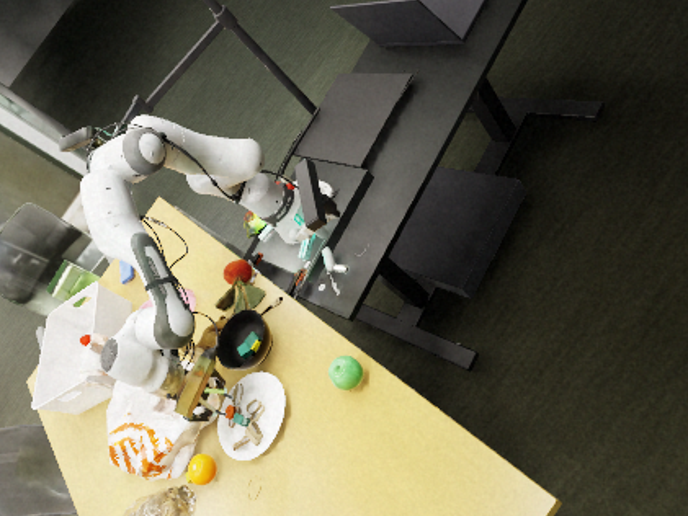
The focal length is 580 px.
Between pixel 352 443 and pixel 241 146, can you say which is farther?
pixel 241 146

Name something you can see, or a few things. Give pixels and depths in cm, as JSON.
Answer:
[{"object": "laptop", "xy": [386, 25], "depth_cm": 187.5}, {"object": "black bowl", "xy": [232, 335], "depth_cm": 160.5}, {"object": "white plate", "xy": [262, 389], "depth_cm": 149.1}]

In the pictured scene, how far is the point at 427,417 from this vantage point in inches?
47.35

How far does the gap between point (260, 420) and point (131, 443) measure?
36.9 cm

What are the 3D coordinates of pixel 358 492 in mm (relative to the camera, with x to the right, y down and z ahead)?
(31, 494, 1211)

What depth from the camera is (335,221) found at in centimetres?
173.3

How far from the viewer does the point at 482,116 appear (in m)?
2.323

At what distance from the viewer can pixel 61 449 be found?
1881 millimetres

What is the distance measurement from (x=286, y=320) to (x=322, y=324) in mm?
127

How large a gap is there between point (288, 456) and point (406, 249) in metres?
1.166

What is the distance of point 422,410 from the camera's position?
1.215 metres

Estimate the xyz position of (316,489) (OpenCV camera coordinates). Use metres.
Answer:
(-0.062, 0.513, 1.271)

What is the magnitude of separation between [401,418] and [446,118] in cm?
92.2

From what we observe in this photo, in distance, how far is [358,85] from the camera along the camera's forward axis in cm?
197.4

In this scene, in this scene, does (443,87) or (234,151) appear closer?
(234,151)

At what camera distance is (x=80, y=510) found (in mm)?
1685

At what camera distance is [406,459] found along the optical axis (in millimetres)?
1186

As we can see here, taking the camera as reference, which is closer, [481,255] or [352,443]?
[352,443]
